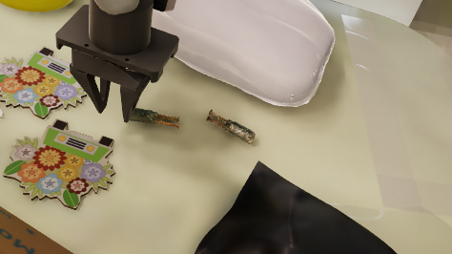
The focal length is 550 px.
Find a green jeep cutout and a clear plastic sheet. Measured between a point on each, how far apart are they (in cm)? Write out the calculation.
Green jeep cutout: at (66, 165), depth: about 58.0 cm
Clear plastic sheet: at (417, 83), depth: about 82.8 cm
Offset in the image plane: about 46.9 cm
Depth offset = 82.8 - 58.0 = 24.8 cm
Distance = sqrt(offset in the image plane^2 + depth offset^2) = sqrt(46.9^2 + 24.8^2) = 53.1 cm
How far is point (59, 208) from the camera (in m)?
0.549
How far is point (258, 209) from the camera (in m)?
0.542
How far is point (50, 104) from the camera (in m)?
0.631
